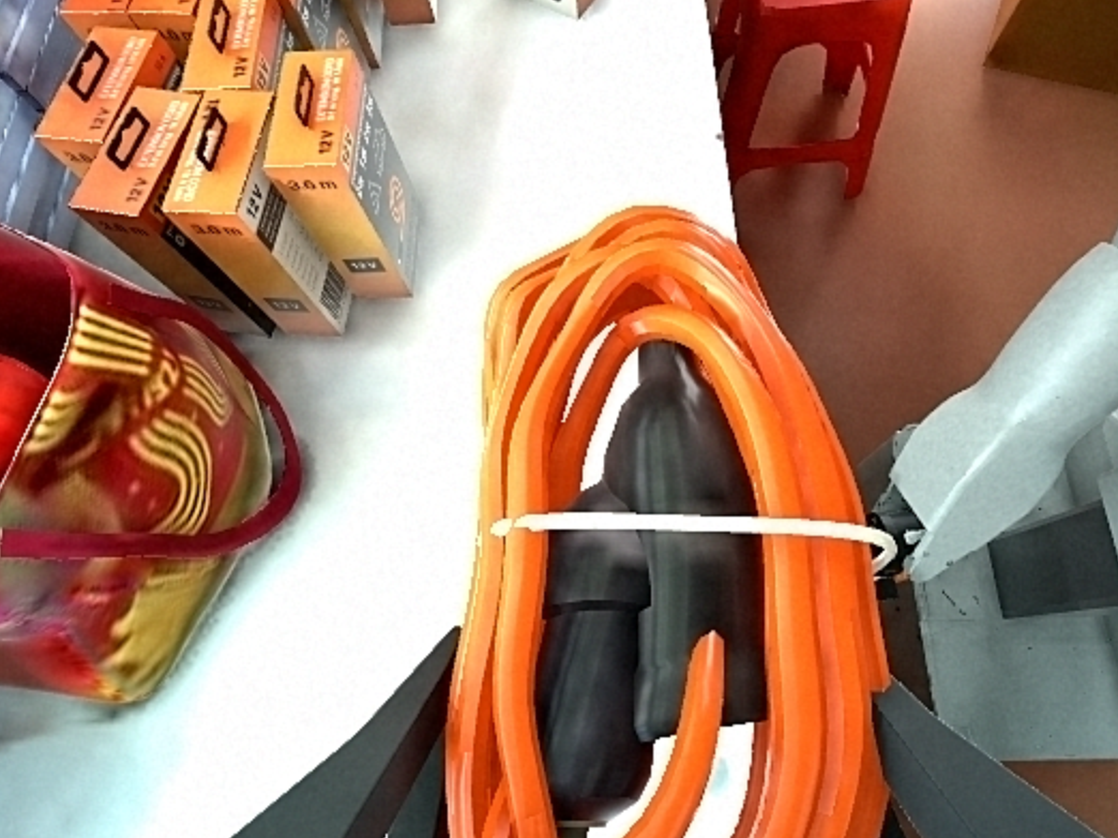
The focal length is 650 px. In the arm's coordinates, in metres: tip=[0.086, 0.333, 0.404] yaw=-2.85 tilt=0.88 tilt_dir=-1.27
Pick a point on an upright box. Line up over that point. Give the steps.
Upright box: pixel (225, 219)
Where the gripper would land: (628, 657)
Offset right in the image ~ -0.265 m
Offset up in the image ~ 0.268 m
Image right, in the arm's axes = (cos(yaw), sin(yaw)) = (cos(-2.85), sin(-2.85)) = (-0.958, -0.287)
Image up, in the arm's axes = (-sin(yaw), cos(yaw)) = (0.287, -0.958)
Move = offset right * image right + offset up * image up = -0.265 * (-0.958, -0.287) + 0.268 * (0.287, -0.958) = (0.331, -0.181) m
Target = tip + move = (0.086, 0.333) + (0.331, -0.181) = (0.417, 0.152) m
Length of the move = sqrt(0.331**2 + (-0.181)**2) = 0.377 m
Lined up already (within 0.02 m)? 0.377 >= 0.02, so no
